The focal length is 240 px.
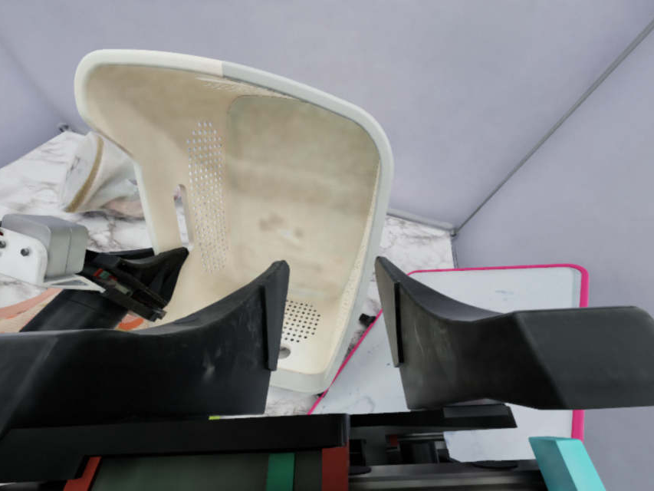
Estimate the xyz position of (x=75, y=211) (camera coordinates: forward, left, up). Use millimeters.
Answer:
(485, 473, 65)

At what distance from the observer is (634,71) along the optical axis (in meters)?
0.331

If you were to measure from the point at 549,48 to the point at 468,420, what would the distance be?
1.923 ft

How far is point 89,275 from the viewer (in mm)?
232

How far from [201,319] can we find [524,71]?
0.606m

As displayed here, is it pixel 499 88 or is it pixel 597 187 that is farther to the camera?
pixel 499 88

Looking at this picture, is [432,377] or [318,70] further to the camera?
[318,70]

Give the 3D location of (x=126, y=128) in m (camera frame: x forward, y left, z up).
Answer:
(0.238, 0.187, 0.111)

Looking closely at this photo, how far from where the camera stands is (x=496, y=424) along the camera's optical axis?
0.063 metres

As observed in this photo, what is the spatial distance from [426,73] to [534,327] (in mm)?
546

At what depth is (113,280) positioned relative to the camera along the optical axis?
0.774ft

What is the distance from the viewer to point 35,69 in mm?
608

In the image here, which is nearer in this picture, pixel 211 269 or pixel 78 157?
pixel 211 269

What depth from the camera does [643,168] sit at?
29.6cm

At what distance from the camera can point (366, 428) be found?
2.62 inches

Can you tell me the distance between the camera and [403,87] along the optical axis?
456 millimetres

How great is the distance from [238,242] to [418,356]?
17.96 inches
